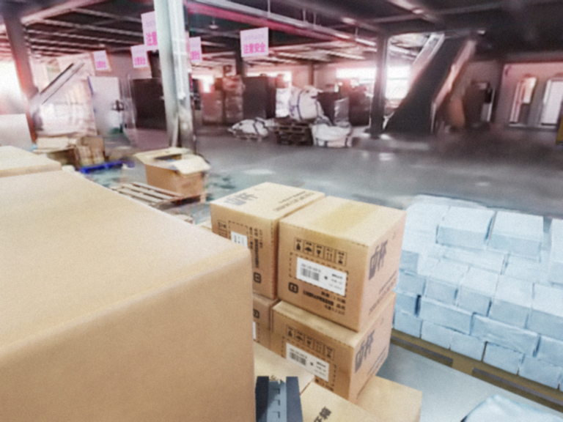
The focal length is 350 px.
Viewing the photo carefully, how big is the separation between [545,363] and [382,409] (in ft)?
5.14

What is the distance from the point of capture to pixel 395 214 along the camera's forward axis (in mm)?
499

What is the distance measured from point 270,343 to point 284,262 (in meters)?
0.13

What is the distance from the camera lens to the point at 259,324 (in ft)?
1.71

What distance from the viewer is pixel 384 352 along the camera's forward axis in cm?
54.4

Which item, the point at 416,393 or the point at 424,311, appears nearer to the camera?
the point at 416,393

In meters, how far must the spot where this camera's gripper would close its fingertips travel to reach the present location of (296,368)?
0.30

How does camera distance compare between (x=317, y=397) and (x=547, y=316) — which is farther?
(x=547, y=316)

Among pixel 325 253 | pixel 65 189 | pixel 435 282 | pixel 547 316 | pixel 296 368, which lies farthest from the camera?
pixel 435 282

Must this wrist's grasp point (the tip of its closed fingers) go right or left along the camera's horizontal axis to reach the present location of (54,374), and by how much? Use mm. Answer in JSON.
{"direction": "left", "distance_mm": 32}

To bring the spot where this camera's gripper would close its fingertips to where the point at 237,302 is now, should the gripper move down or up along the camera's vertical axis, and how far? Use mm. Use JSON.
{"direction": "up", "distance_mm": 37}

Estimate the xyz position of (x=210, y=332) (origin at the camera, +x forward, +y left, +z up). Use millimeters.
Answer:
(71, 14, -25)

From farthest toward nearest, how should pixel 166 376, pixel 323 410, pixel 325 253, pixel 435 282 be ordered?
pixel 435 282, pixel 325 253, pixel 323 410, pixel 166 376

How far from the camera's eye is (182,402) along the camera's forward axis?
69 mm

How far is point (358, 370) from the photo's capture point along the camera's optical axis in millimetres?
450

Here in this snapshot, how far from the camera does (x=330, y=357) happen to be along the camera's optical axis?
1.458 ft

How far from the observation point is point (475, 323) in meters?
1.68

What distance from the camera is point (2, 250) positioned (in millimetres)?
73

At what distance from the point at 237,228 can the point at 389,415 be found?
0.33 metres

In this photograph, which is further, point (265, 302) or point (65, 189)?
point (265, 302)

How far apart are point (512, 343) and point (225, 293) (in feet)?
6.47

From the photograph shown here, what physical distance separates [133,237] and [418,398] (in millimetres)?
533

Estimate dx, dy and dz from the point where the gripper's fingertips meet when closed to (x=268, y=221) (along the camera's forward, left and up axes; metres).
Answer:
(0.359, 0.016, 0.042)

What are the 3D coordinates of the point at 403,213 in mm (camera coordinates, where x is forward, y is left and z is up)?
(502, -176, -4)

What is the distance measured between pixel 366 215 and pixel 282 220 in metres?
0.12

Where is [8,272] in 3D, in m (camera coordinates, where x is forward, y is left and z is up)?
(0.064, 0.050, -0.011)

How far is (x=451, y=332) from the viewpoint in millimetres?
1783
